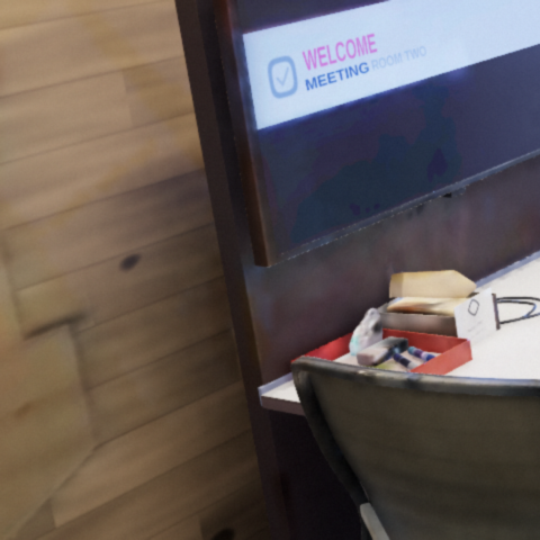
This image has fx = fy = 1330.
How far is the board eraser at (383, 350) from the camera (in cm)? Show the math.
Actual size ≈ 12.2 cm
Edge pixels: (359, 363), (407, 339)
Size in the image = √((407 − 359)² + (363 − 339)²) = 54 px
Depth = focal length × actual size / size in the image = 1330 × 12.2 / 54 = 300.5 cm
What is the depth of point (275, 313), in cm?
281.0
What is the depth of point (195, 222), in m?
3.030
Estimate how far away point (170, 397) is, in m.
3.005
